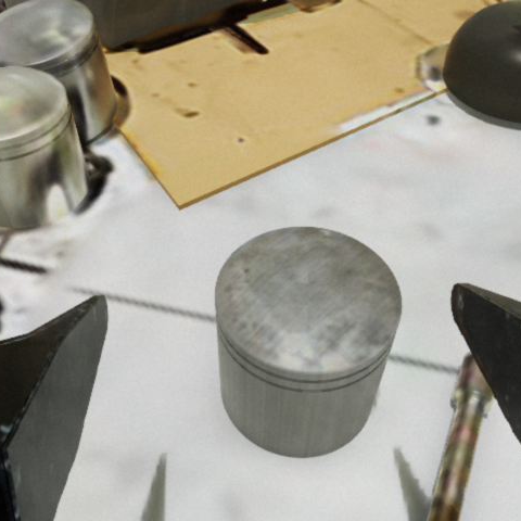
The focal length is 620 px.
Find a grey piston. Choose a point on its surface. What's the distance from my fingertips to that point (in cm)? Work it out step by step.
Where the fingertips would meet: at (277, 294), depth ≈ 13.4 cm
Grey piston: at (301, 388), depth ≈ 16.9 cm
Ahead = object depth − fingertip depth = 16.9 − 13.4 = 3.5 cm
Right of the fingertips ≈ 1.0 cm
Down from the fingertips ≈ 2.8 cm
Distance = √(ahead² + right² + down²) = √(3.5² + 1.0² + 2.8²) = 4.6 cm
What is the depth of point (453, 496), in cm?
18.3
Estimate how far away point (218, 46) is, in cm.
36.7
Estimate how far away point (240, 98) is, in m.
0.332
